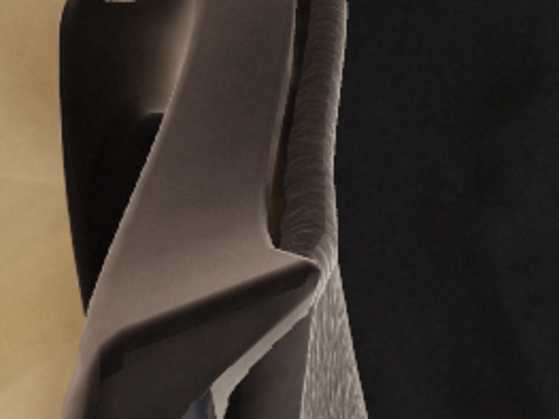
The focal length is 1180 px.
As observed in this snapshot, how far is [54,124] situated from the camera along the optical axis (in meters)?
0.940

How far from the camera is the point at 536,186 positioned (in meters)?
0.526

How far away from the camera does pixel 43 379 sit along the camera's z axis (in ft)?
3.264

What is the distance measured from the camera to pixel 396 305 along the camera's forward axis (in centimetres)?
52.3

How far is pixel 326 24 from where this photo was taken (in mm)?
260

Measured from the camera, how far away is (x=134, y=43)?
36.5 cm

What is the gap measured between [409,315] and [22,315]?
1.725 feet

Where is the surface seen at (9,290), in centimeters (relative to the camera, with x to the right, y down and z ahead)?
(-22.4, 6.7, 96.5)

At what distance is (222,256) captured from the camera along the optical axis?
0.521 ft

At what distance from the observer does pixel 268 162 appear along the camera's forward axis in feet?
0.676

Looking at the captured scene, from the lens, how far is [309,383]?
0.875ft

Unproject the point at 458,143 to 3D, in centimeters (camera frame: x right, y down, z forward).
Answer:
(7.5, -2.8, 51.0)

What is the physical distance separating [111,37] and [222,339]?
10.36 inches

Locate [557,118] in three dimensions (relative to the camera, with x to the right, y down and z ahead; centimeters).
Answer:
(11.9, -3.9, 52.0)
